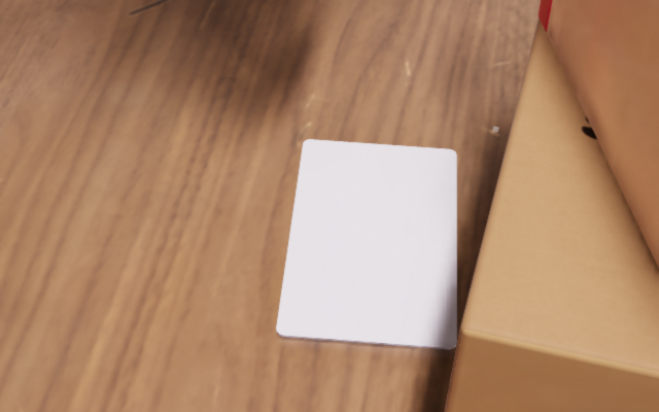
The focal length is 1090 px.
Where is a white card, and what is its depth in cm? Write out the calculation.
Pixel: (381, 273)
Edges: (289, 237), (457, 250)
Size in the image = sqrt((457 - 289)**2 + (250 - 237)**2) = 169 px
Real size ~ 5.4 cm
Depth = focal length * real size / size in the image = 1090 * 5.4 / 169 = 34.8 cm
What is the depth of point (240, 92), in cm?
40.6
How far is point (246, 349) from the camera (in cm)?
32.3
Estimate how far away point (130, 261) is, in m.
0.347
